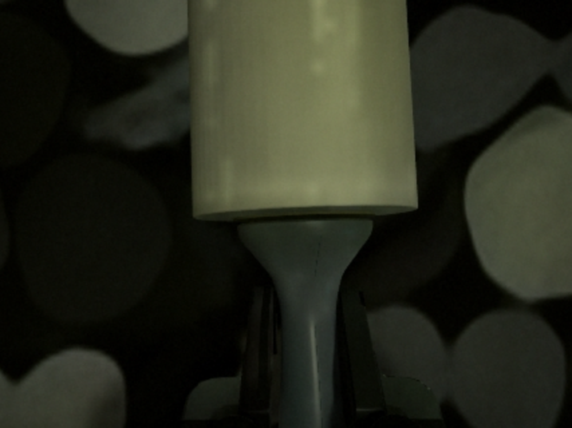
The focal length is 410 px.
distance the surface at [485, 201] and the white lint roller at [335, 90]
It's about 12.9 centimeters.
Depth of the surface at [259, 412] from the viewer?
Somewhere near 8.7 centimeters.
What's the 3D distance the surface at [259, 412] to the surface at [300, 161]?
Roughly 5.4 centimeters.
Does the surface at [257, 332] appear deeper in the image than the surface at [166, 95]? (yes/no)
no
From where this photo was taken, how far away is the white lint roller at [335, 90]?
Somewhere near 8.9 centimeters.
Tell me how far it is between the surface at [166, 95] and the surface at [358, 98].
approx 14.5 centimeters
